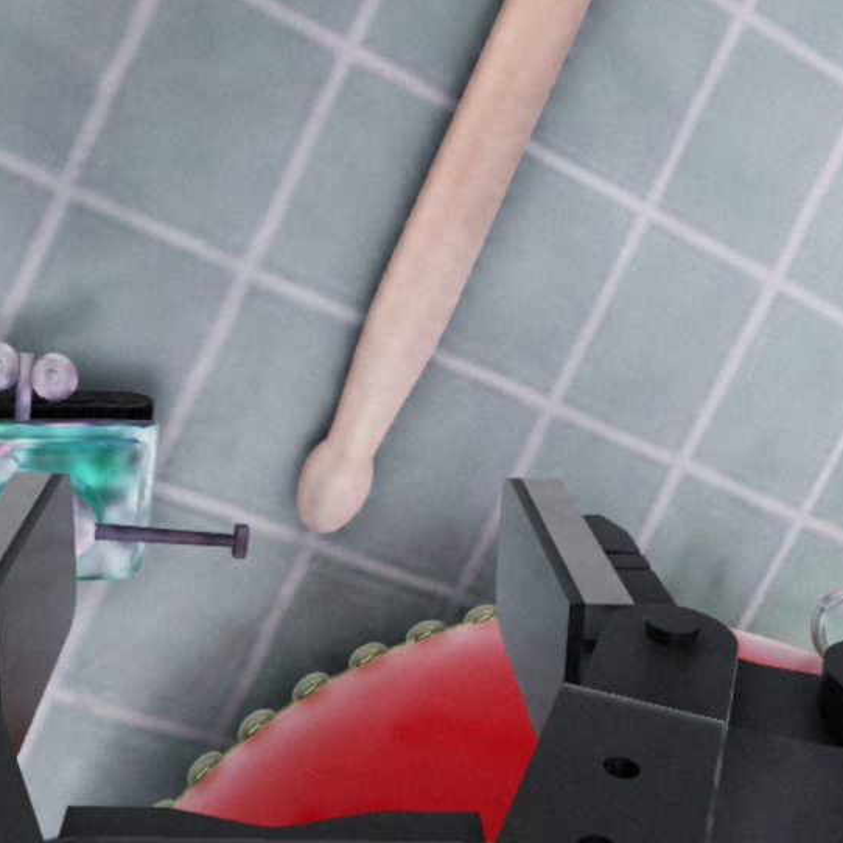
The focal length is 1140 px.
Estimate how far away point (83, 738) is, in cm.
23.1
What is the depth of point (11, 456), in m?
0.193
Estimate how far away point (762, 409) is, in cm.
26.3
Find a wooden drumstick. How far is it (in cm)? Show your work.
Location: (358, 423)
Endpoints: (459, 103), (530, 134)
Apparent size = √((530 − 459)² + (134 − 103)²) = 77 px
True size ≈ 1.5 cm
Distance from the camera = focal length × true size ÷ apparent size = 1140 × 1.5 ÷ 77 = 22.2 cm
